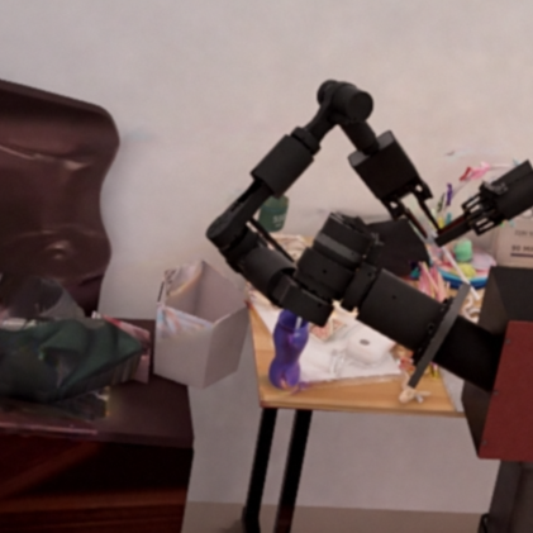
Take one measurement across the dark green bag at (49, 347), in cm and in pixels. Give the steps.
Actual size ≈ 17.2 cm
Opposite edges: (48, 403), (51, 316)
Size in pixels = √((51 − 48)² + (403 − 316)²) = 87 px
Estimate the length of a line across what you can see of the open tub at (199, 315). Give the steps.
Actual size ≈ 25.2 cm
Opposite edges: (185, 384), (214, 267)
Size in pixels = √((214 − 185)² + (384 − 267)²) = 121 px
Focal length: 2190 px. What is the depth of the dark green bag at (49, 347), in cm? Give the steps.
Depth = focal length × actual size ÷ size in pixels = 2190 × 17.2 ÷ 87 = 433.0 cm
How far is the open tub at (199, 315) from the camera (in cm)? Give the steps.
Depth = focal length × actual size ÷ size in pixels = 2190 × 25.2 ÷ 121 = 456.1 cm
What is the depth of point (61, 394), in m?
4.322
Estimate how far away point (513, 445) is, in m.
3.534
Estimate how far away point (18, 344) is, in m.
4.302
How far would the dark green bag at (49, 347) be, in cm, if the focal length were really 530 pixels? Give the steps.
Depth = focal length × actual size ÷ size in pixels = 530 × 17.2 ÷ 87 = 104.8 cm
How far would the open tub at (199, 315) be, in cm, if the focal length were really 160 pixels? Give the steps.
Depth = focal length × actual size ÷ size in pixels = 160 × 25.2 ÷ 121 = 33.3 cm
